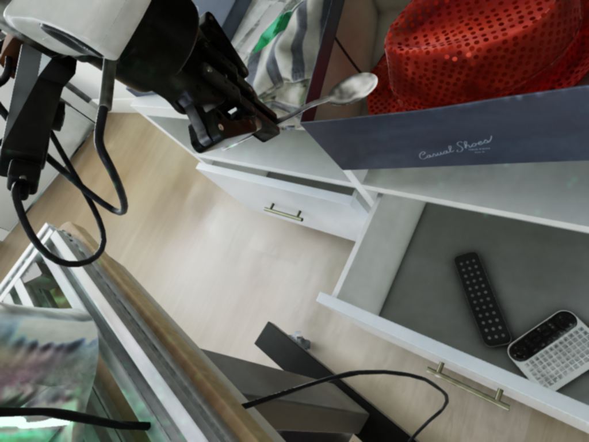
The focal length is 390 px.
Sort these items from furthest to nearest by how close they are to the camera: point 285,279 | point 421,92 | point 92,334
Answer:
point 285,279
point 421,92
point 92,334

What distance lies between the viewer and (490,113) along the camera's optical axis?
335 mm

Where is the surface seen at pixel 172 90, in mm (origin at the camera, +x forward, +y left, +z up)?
(266, 84, 90)

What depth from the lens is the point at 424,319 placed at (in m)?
0.83

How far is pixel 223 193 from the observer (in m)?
1.58

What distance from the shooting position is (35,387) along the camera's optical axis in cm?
30.4

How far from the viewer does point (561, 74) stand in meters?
0.41

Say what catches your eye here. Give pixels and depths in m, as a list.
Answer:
- metal utensil [347, 93]: 0.353 m

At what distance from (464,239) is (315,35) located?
0.56 m

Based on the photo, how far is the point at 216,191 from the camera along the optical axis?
1.61m

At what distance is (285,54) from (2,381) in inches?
18.65

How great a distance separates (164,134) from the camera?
2.04 m

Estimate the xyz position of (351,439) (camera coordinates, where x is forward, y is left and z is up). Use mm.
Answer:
(936, -136, -526)

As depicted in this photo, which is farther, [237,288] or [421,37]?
[237,288]

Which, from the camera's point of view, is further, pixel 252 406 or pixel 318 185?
pixel 318 185

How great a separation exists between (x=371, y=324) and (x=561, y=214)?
322mm

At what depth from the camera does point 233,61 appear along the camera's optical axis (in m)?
0.34

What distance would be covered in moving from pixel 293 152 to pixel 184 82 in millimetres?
622
